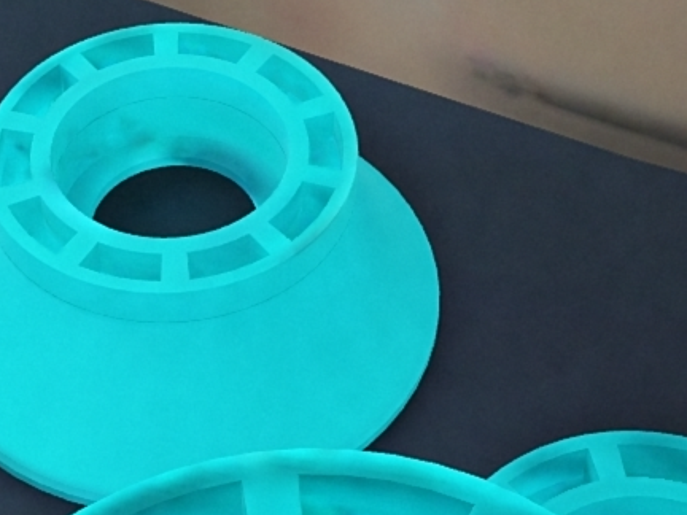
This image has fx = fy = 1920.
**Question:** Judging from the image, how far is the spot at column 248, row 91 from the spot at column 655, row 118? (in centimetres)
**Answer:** My estimate is 6.9 cm.

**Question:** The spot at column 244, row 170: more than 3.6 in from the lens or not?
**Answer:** yes

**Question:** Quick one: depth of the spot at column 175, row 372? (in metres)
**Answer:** About 0.207 m from the camera.

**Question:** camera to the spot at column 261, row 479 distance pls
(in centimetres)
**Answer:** It's about 9.9 cm away.

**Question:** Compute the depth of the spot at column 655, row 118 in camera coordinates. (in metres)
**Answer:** 0.264 m or so.

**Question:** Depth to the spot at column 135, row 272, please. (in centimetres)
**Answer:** Looks like 20.6 cm.

